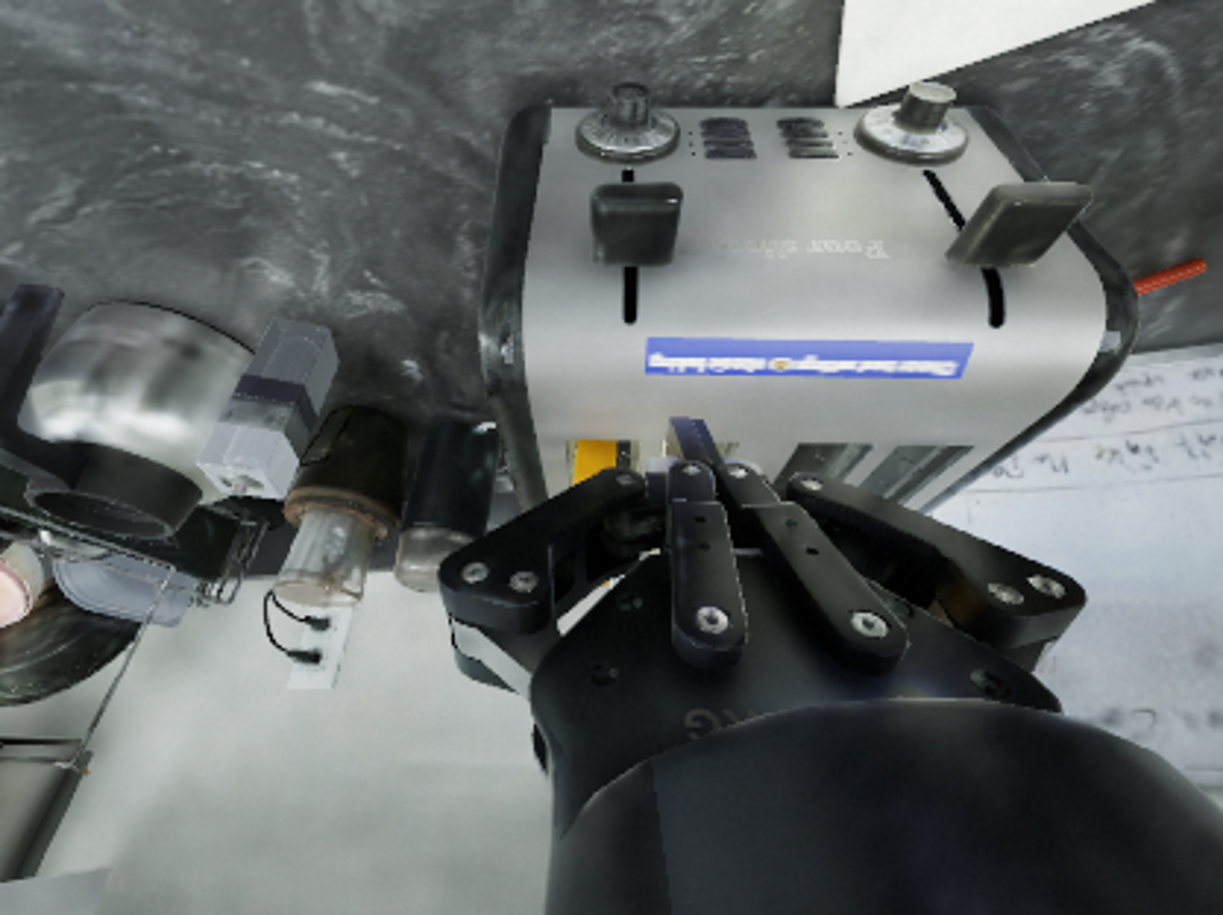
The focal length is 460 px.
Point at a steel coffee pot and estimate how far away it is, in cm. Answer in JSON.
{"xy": [54, 417], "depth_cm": 34.0}
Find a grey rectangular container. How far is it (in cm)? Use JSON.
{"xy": [256, 417], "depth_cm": 34.9}
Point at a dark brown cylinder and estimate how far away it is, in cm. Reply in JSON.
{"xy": [371, 488], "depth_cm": 44.9}
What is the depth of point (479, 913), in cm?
44.4
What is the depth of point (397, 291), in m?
0.373
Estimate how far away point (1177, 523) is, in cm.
38.7
